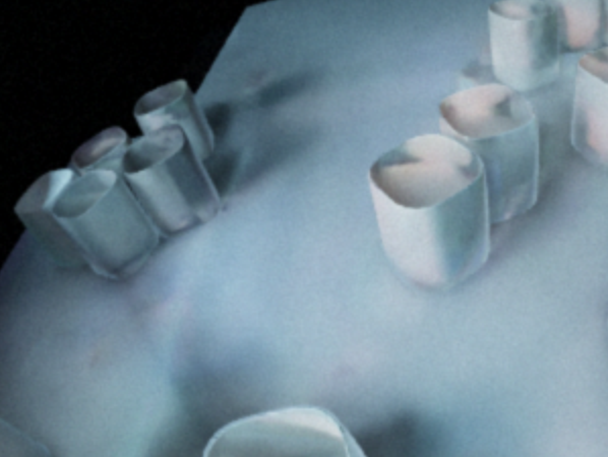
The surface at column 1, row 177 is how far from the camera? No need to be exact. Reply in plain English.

About 148 centimeters from the camera.

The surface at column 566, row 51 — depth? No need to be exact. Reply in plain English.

Looks like 51 centimeters.

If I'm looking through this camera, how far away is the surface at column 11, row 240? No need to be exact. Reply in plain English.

Around 151 centimeters.

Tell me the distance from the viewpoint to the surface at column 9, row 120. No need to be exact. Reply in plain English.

Maybe 153 centimeters.

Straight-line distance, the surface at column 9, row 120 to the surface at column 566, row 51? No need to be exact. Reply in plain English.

Looks like 182 centimeters.

